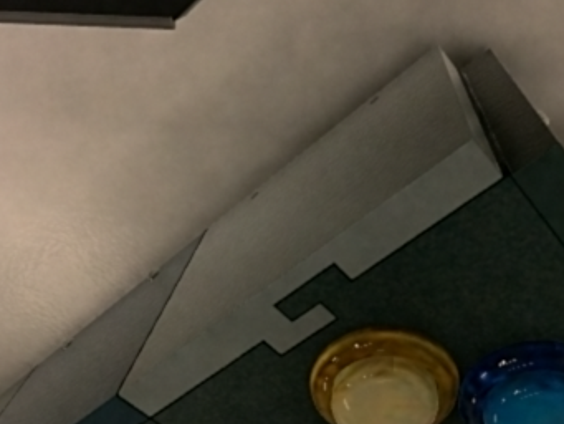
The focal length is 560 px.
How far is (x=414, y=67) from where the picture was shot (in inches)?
6.23

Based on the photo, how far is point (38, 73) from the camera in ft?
0.62

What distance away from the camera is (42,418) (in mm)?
172

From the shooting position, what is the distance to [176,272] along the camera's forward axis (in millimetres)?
186

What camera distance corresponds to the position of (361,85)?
173 mm

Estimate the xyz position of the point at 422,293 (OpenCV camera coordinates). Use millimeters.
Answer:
(29, 17, 110)

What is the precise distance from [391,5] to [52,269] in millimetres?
156

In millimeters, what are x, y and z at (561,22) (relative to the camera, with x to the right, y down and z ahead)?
(82, -56, 153)

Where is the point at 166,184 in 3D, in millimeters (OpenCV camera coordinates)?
(-37, -9, 202)

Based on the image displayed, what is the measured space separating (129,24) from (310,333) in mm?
83

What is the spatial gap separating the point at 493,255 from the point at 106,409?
9.6cm

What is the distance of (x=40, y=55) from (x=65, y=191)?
46mm

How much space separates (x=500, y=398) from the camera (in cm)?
11.1

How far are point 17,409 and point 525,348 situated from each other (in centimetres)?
17.2

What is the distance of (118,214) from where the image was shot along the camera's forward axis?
21.1 centimetres

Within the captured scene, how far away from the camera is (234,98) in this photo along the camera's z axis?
0.599 ft

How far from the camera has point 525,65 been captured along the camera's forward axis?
0.16m

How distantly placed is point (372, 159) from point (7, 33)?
4.88 inches
